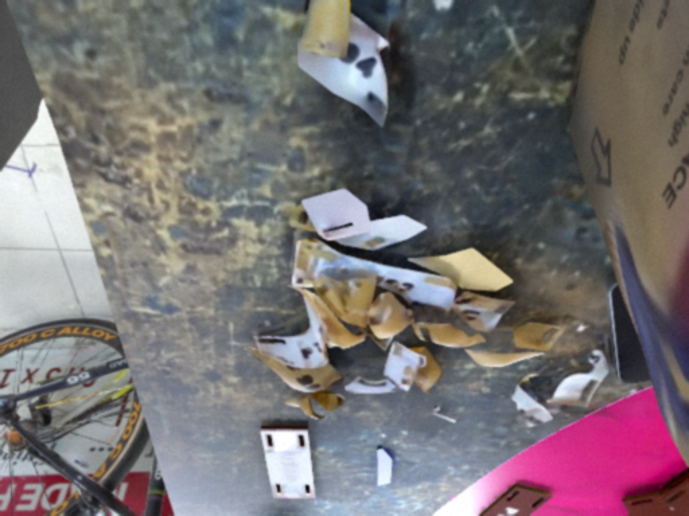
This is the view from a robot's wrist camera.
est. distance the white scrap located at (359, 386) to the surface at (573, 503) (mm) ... 204
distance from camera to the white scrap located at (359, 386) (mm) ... 364
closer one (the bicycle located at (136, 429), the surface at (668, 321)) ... surface at (668, 321)
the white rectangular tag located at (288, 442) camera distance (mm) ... 416
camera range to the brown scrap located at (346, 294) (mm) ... 313
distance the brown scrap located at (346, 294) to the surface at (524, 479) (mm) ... 217
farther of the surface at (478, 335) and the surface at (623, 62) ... surface at (478, 335)
